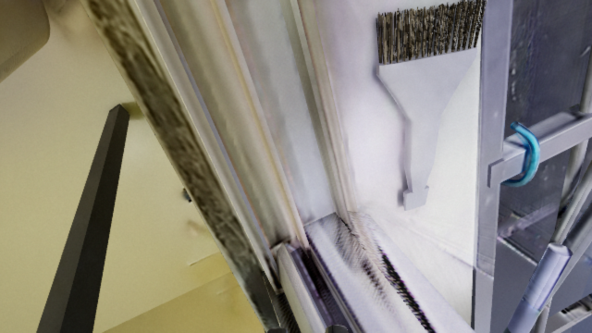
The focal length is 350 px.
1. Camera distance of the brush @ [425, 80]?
about 9 in
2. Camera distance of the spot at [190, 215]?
about 54 in
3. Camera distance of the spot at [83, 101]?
about 41 in
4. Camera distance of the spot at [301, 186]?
about 9 in
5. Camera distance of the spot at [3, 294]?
about 49 in
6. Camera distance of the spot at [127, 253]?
about 53 in
